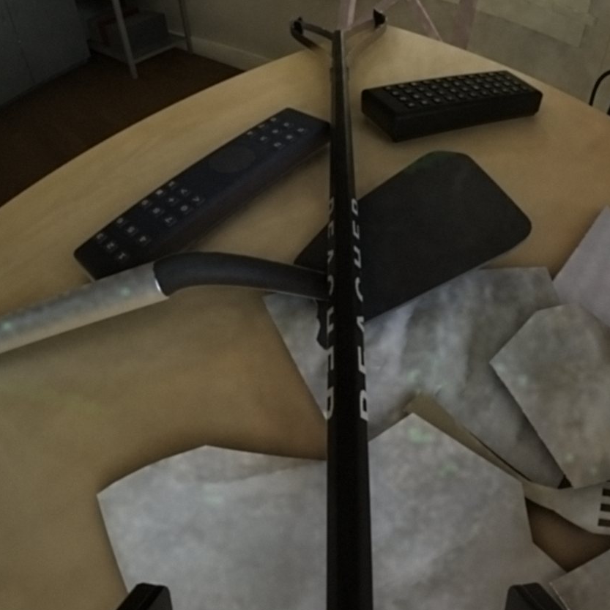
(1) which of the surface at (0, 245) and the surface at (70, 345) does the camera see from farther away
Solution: the surface at (0, 245)
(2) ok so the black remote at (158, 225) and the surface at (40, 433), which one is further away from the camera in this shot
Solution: the black remote at (158, 225)
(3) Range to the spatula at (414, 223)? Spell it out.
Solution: two hundred twenty-five millimetres
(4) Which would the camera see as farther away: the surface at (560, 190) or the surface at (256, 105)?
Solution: the surface at (256, 105)
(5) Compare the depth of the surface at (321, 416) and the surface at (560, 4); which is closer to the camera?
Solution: the surface at (321, 416)
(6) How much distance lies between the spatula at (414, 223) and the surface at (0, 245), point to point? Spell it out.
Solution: three hundred millimetres
